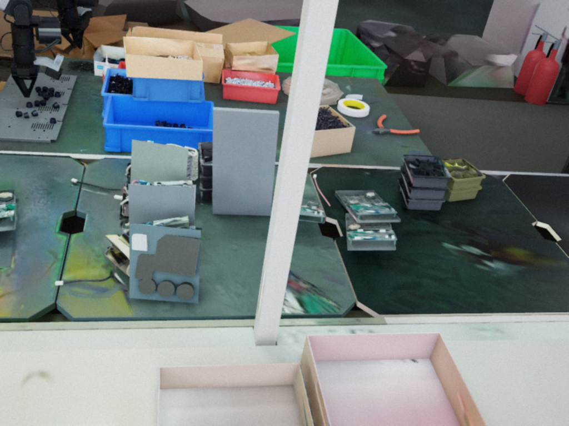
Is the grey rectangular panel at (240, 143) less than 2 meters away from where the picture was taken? yes
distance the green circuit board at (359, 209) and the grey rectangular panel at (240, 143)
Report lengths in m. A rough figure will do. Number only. 0.3
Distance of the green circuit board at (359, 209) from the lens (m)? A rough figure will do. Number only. 1.5
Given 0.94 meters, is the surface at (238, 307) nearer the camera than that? no
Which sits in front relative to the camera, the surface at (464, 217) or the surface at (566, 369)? surface at (566, 369)
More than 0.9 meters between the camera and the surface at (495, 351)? yes
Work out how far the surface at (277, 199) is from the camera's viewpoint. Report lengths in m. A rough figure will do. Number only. 1.0
